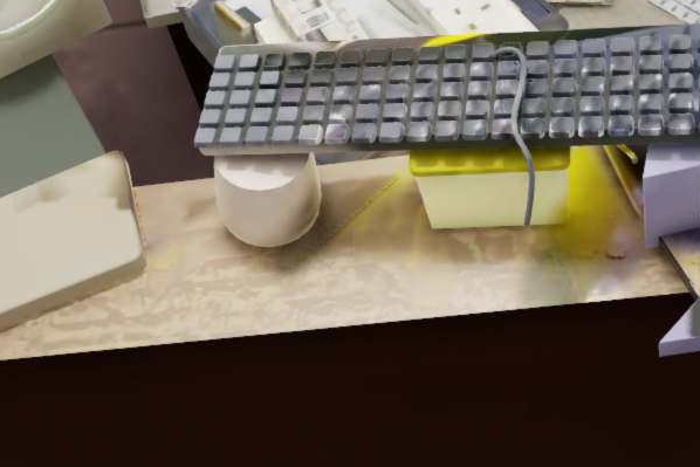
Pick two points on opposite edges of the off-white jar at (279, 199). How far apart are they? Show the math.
Physical size ≈ 8.0 cm
Edge pixels: (216, 201), (320, 198)
Size in pixels = sqrt((320 - 216)^2 + (201 - 198)^2) = 104 px
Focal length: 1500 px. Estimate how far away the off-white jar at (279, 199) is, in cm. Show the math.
Depth = focal length * physical size / size in pixels = 1500 * 8.0 / 104 = 115.4 cm
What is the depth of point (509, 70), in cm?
108.5
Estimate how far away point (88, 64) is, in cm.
278.8
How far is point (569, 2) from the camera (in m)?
1.413
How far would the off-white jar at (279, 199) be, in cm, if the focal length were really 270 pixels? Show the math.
Depth = focal length * physical size / size in pixels = 270 * 8.0 / 104 = 20.8 cm
